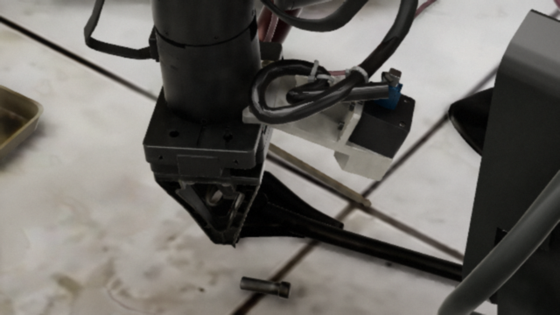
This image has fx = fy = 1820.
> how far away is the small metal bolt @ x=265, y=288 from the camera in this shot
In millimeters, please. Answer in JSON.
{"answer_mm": 1144}
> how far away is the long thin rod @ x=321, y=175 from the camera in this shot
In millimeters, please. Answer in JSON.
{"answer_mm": 1227}
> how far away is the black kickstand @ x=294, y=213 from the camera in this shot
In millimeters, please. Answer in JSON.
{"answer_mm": 1185}
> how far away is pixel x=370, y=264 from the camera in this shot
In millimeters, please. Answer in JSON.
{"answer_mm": 1173}
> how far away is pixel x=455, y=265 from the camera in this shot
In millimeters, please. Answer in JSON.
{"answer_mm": 1156}
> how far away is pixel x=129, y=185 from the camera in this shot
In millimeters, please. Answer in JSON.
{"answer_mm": 1220}
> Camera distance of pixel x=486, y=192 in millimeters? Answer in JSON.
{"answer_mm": 606}
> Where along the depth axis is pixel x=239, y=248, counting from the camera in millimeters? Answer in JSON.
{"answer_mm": 1180}
